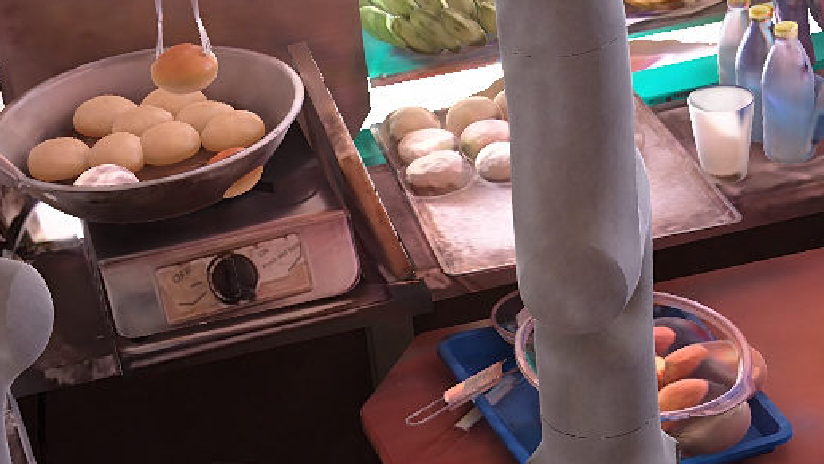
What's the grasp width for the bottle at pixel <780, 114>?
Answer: ~0.06m.
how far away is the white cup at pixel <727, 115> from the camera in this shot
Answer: ~2.71m.
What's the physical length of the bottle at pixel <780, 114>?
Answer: ~0.16m.
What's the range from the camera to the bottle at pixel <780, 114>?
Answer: ~2.75m.
